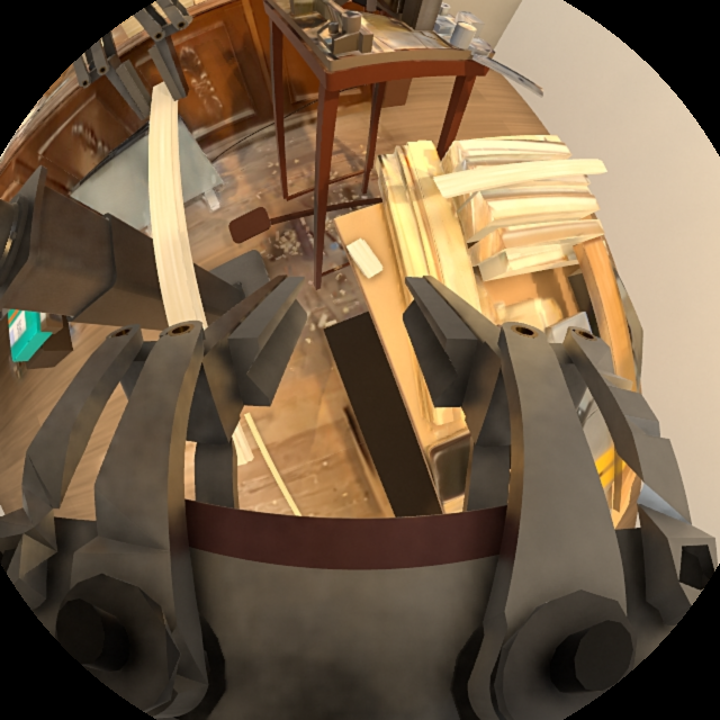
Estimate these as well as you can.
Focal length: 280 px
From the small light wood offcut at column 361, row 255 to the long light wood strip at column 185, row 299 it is 22.2 cm.
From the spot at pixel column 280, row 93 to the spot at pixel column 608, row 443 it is 96.5 cm.
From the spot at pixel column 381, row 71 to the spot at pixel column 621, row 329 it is 44.8 cm.
